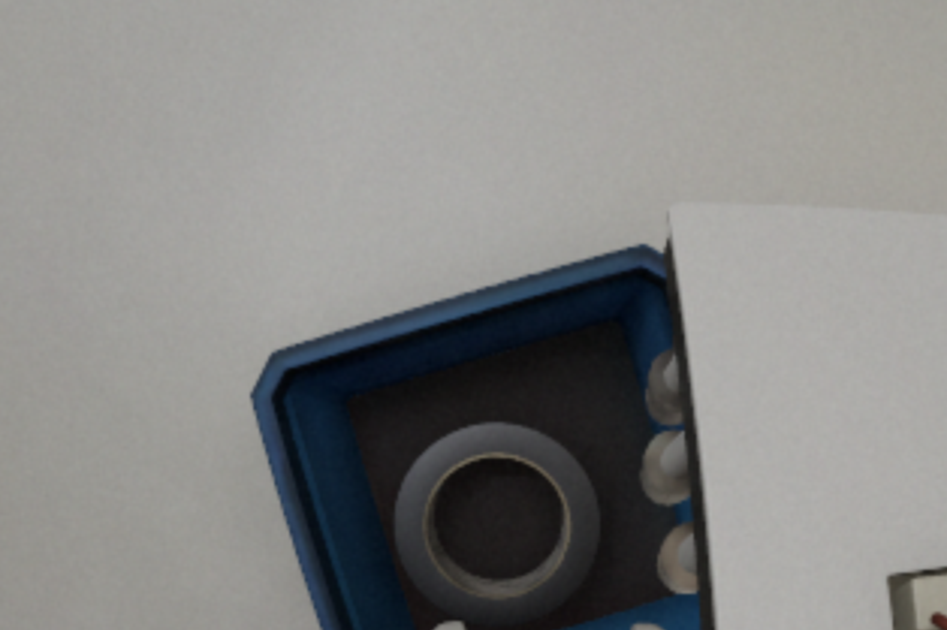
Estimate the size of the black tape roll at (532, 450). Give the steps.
Actual size ≈ 5.9 cm
Opposite edges: (392, 524), (600, 524)
Apparent size = 600 − 392 = 208 px
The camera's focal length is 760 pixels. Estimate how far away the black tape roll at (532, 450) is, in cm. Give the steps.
Distance = focal length × actual size / apparent size = 760 × 5.9 / 208 = 21.6 cm
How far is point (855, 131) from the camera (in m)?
0.236
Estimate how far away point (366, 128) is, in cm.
23.6
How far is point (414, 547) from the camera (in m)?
0.211
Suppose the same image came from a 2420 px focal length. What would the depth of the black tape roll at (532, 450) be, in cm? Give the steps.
Distance = focal length × actual size / apparent size = 2420 × 5.9 / 208 = 68.6 cm
